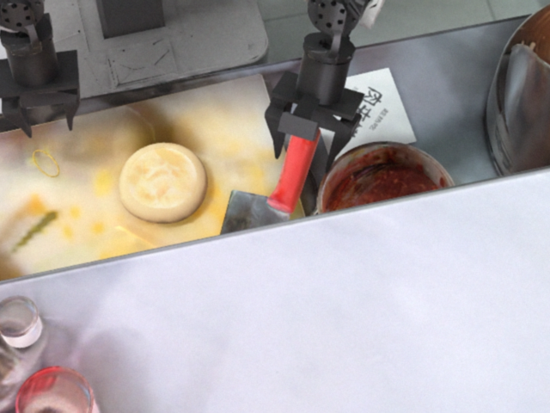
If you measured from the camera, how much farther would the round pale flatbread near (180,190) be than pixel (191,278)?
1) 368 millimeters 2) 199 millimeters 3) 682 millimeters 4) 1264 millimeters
1)
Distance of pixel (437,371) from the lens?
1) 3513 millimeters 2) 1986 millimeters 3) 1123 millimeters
3)
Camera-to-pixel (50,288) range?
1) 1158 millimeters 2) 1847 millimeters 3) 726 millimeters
1)
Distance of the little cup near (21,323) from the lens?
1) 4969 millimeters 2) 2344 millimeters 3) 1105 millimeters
3)
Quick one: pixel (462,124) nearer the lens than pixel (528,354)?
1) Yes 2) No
2)
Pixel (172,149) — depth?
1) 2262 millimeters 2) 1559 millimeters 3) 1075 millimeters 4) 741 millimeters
2)
